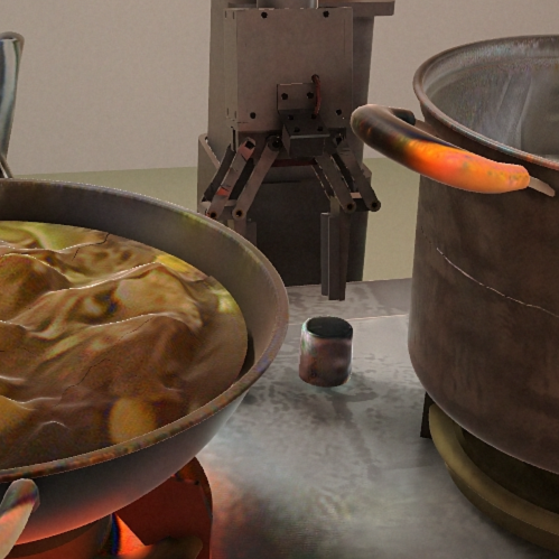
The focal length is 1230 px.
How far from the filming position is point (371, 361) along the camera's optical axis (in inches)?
36.86

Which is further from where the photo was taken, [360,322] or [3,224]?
[360,322]

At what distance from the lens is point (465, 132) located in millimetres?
645

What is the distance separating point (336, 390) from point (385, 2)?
0.467m

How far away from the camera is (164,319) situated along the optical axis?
2.149 feet

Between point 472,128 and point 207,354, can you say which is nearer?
point 207,354

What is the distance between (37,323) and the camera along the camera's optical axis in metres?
0.662

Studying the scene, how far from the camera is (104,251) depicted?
0.759 m

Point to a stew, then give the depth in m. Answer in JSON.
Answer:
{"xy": [59, 339], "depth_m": 0.650}

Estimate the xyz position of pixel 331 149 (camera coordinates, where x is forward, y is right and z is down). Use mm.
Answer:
(860, 36, -91)

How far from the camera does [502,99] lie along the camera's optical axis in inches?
32.90

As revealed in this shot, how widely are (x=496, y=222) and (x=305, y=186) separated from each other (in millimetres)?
623

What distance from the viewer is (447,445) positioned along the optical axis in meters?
0.785

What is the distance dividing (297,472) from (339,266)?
0.162 m

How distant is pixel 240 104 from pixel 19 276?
0.709ft

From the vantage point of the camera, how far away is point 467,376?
705 mm

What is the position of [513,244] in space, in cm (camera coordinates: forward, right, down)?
(64.9, 12.4, -1.8)

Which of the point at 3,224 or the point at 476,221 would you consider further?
the point at 3,224
